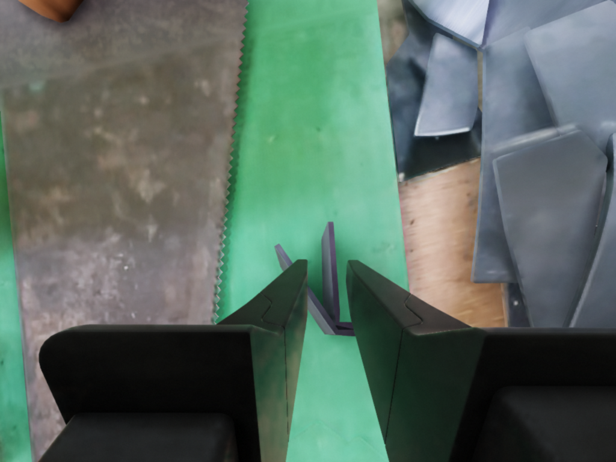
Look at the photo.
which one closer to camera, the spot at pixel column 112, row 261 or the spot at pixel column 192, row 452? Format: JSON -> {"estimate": "spot at pixel column 192, row 452"}
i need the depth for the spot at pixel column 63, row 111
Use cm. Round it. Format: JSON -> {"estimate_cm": 15}
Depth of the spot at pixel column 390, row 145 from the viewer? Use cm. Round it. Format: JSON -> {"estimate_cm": 16}
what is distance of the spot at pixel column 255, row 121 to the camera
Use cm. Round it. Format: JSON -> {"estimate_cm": 16}
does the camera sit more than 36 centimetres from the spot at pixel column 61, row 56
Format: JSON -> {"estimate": false}
